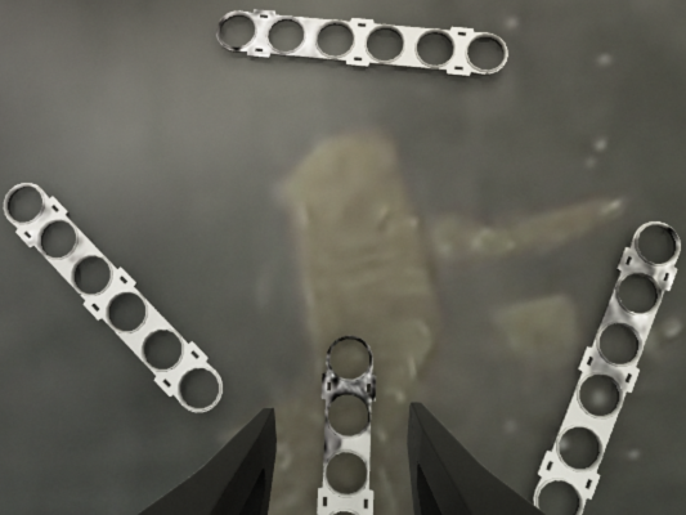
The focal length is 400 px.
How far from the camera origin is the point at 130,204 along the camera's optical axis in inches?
6.13

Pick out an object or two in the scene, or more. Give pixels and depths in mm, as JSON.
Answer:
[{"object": "strip", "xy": [363, 449], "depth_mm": 144}]

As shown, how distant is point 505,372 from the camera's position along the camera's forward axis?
0.491 ft

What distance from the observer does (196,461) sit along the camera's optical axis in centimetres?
14.6

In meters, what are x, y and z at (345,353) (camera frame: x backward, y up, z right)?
(-0.150, -0.036, 0.001)

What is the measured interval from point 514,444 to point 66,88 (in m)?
0.222

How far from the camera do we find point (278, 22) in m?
0.163

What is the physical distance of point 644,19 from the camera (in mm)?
164

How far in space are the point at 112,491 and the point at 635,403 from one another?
0.631ft

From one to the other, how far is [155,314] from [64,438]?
5.6 cm

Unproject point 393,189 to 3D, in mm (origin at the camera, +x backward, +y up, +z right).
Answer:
(-157, 26, 19)

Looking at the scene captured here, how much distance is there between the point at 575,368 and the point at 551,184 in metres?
0.069

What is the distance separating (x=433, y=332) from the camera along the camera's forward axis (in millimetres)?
151

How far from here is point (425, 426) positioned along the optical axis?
0.088 meters

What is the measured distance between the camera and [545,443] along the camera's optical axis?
14.7 centimetres
